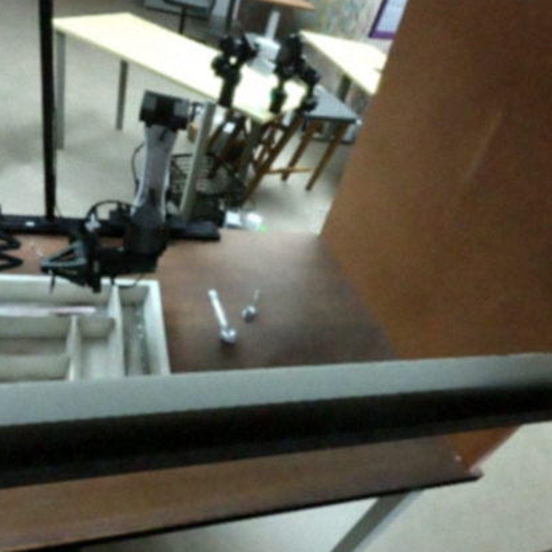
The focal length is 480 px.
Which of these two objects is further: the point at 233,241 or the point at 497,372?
the point at 233,241

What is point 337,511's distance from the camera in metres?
1.637

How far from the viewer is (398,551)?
1.598 meters

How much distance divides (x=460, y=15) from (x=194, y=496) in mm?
1028

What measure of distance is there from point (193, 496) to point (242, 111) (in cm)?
183.1

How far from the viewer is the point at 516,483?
1.970 metres

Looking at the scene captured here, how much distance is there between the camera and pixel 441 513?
1.757 m

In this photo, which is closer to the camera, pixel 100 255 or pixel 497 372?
pixel 497 372

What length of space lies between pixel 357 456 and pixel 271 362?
25.6cm

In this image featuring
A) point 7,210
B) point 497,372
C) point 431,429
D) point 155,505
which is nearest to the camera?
point 431,429

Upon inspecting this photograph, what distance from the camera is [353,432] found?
48.2 cm

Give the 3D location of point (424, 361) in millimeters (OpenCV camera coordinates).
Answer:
(180, 106, 611)

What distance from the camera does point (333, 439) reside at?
48.0cm

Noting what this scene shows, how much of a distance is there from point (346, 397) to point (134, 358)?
0.563 m

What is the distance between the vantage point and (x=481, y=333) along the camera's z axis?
0.970 meters

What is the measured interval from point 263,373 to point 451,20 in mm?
884

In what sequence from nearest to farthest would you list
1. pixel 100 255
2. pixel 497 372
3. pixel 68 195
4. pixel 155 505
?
pixel 497 372
pixel 155 505
pixel 100 255
pixel 68 195

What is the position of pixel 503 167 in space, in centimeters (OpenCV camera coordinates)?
(40.5, -19.4, 92.2)

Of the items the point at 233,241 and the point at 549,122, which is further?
the point at 233,241

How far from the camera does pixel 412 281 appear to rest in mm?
1152

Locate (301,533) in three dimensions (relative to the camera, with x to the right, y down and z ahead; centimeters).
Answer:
(7.7, 82.6, 153.7)

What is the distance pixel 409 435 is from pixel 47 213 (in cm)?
98.8

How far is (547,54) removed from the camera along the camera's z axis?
2.745 ft
